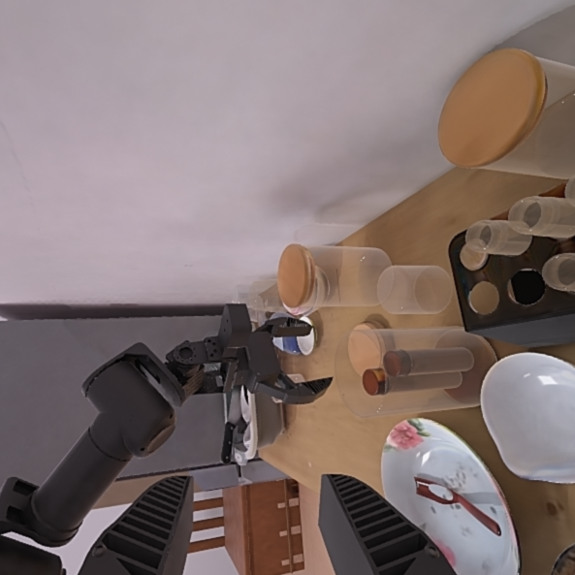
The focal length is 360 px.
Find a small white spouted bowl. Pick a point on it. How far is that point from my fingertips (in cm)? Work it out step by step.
Where the fingertips would meet: at (256, 488), depth: about 15.2 cm
Small white spouted bowl: at (531, 400), depth: about 37.0 cm
Ahead = object depth - fingertip depth = 37.0 - 15.2 = 21.8 cm
Right of the fingertips: about 29.4 cm
Down from the fingertips: about 2.5 cm
Total distance = sqrt(ahead^2 + right^2 + down^2) = sqrt(21.8^2 + 29.4^2 + 2.5^2) = 36.7 cm
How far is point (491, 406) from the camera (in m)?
0.387
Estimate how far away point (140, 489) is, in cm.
109.0
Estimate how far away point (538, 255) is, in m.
0.294
